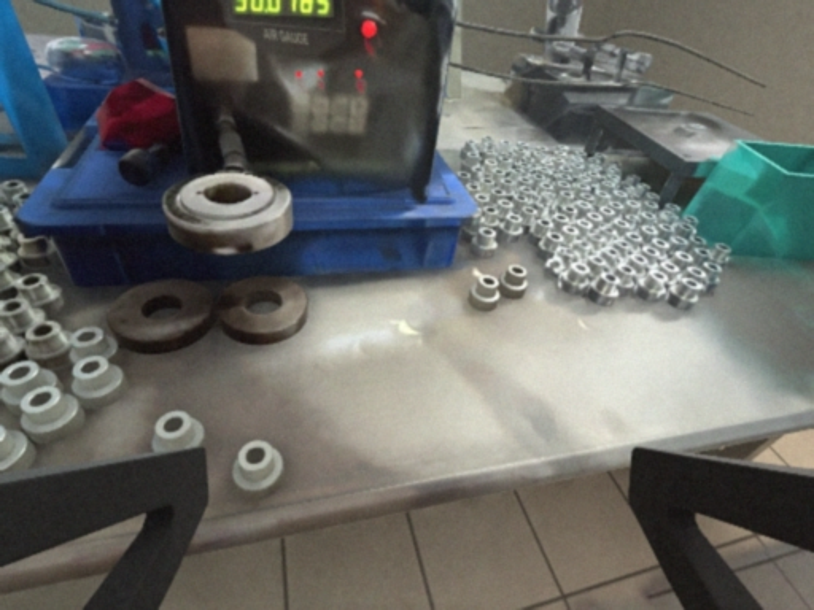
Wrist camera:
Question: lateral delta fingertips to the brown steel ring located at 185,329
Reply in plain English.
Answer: From here, 17 centimetres left.

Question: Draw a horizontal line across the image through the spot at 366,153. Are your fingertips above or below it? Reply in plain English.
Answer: The fingertips appear below the spot at 366,153 in the image.

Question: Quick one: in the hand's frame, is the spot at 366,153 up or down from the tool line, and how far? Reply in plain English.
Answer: For the arm to point straight at the spot at 366,153, its up/down shift in gripper coordinates is 13 centimetres up.

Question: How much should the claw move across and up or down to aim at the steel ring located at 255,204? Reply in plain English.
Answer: Needs 11 centimetres left and 8 centimetres up to point at the steel ring located at 255,204.

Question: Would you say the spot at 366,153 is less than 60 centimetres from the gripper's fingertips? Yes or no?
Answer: Yes

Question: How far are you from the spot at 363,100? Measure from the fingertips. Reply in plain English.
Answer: That's about 32 centimetres.

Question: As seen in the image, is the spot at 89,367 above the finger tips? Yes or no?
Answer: Yes.

